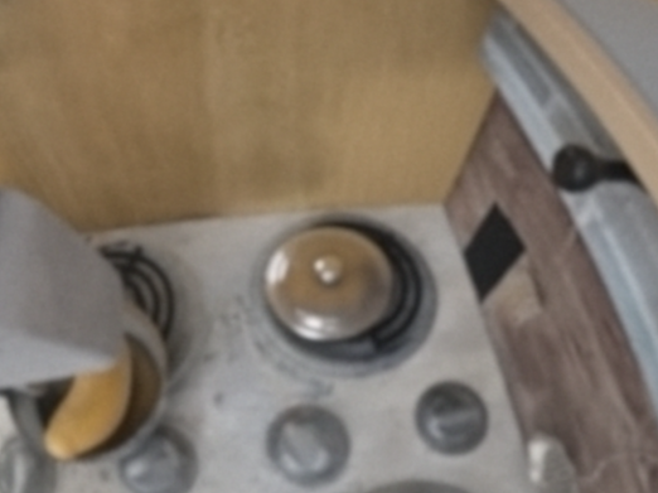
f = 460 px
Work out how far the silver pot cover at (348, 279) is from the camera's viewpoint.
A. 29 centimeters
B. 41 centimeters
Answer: A. 29 centimeters
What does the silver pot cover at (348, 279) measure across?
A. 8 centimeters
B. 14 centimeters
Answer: A. 8 centimeters
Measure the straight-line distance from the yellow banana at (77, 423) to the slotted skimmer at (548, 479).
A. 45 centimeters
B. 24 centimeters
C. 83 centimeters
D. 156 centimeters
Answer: B. 24 centimeters
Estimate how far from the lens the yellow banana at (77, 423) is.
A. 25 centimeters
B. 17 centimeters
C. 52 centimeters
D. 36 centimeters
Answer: B. 17 centimeters
